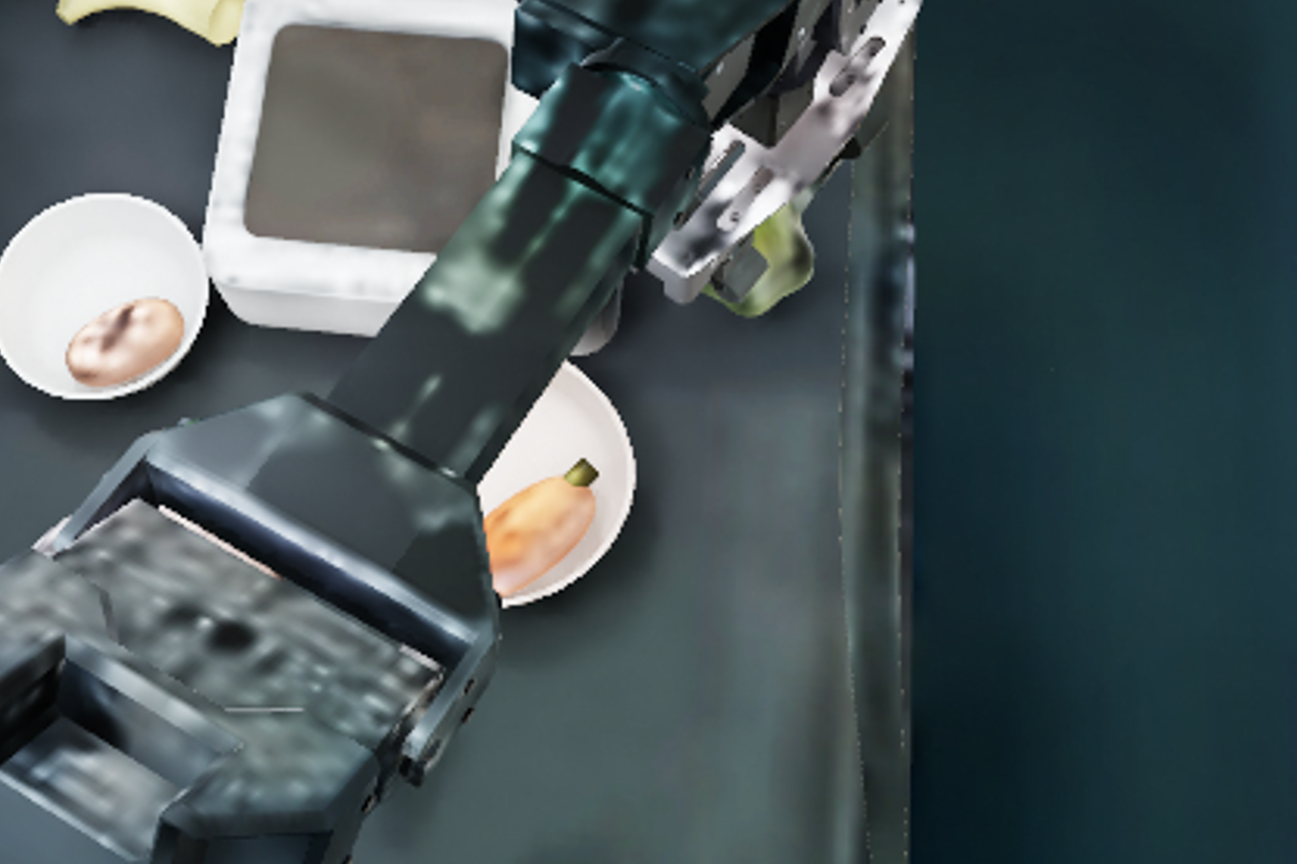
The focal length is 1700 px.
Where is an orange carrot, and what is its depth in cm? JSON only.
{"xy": [531, 544], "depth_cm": 71.9}
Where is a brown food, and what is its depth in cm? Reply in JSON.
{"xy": [126, 329], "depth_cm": 75.8}
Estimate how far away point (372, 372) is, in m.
0.434
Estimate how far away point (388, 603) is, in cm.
40.8
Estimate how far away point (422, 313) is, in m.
0.443
